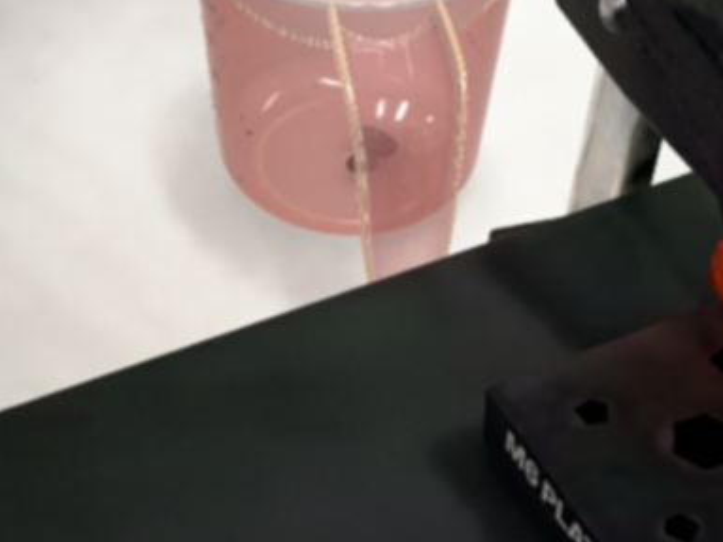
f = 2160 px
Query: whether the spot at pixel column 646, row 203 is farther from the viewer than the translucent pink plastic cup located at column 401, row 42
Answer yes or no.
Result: no
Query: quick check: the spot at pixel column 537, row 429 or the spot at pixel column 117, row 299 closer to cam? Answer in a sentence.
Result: The spot at pixel column 537, row 429 sits closer.
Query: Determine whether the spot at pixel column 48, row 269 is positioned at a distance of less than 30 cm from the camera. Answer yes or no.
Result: no
